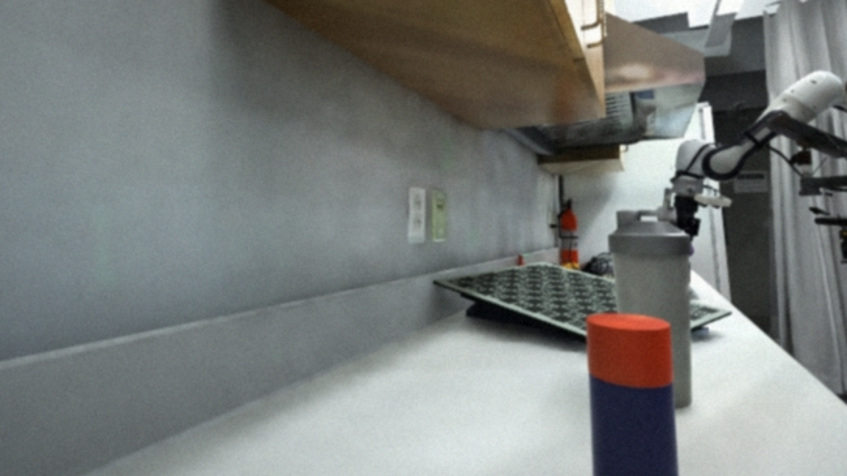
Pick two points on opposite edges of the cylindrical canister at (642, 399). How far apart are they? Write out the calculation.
Actual span ≈ 5.1 cm
Opposite edges: (590, 402), (674, 398)
Span in the image = √((674 - 590)² + (402 - 398)²) = 84 px
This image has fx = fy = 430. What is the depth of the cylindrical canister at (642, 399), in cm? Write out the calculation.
Distance from the camera = focal length × actual span / span in the image = 430 × 5.1 / 84 = 26.1 cm
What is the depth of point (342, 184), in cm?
68.6
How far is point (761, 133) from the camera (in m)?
1.227
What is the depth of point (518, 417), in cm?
45.4
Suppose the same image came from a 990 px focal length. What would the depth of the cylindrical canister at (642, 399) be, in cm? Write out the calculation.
Distance from the camera = focal length × actual span / span in the image = 990 × 5.1 / 84 = 60.1 cm
